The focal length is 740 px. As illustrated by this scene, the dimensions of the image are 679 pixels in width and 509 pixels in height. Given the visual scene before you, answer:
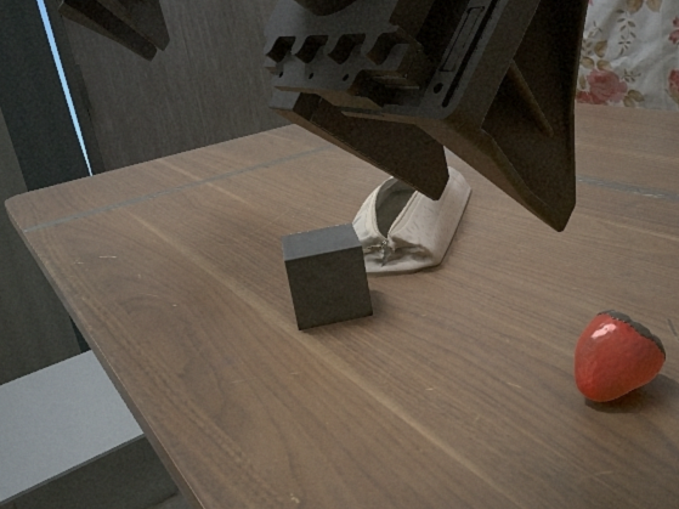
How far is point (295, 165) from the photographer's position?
3.147ft

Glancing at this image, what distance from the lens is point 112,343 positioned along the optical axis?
0.542 metres

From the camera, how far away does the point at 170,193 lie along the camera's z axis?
926mm

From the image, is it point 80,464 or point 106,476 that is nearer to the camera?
point 80,464

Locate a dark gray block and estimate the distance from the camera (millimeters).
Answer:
[326,266], 495 millimeters

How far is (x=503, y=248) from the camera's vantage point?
586mm

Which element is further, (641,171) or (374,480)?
(641,171)

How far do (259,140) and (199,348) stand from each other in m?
0.686

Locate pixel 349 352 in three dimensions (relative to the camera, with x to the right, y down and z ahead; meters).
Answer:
(0.006, 0.062, 0.469)

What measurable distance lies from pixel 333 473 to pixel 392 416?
0.170 feet

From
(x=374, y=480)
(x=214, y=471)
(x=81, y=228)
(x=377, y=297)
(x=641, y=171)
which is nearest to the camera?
(x=374, y=480)

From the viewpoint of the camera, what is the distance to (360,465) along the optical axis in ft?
1.182

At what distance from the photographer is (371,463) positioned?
361mm

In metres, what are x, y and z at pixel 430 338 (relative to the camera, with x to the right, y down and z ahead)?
(0.058, 0.053, 0.468)

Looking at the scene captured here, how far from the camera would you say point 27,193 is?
1057 millimetres

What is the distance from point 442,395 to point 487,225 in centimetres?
26.8

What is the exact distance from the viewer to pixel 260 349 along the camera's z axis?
494mm

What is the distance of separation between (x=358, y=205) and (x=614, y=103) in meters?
0.453
